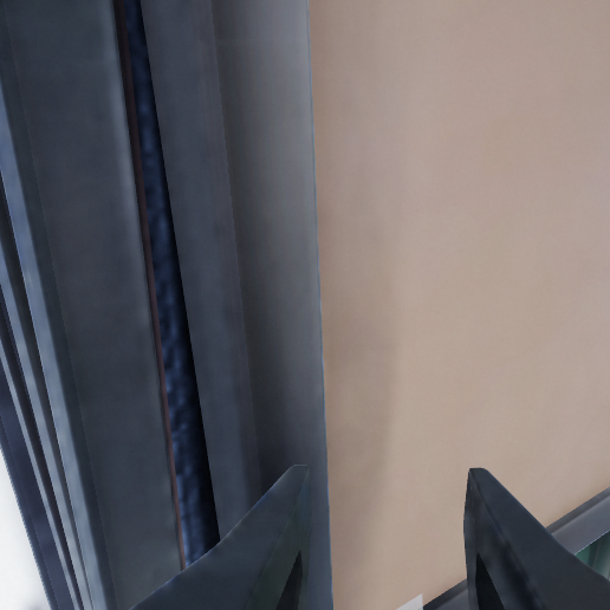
Query: I want to know how far point (427, 149) is from the camera.
Result: 12.6 centimeters
Query: What's the camera's distance to point (189, 71)?
Result: 10.2 centimeters
Query: So which is further, point (598, 415) or point (135, 6)?
Result: point (598, 415)
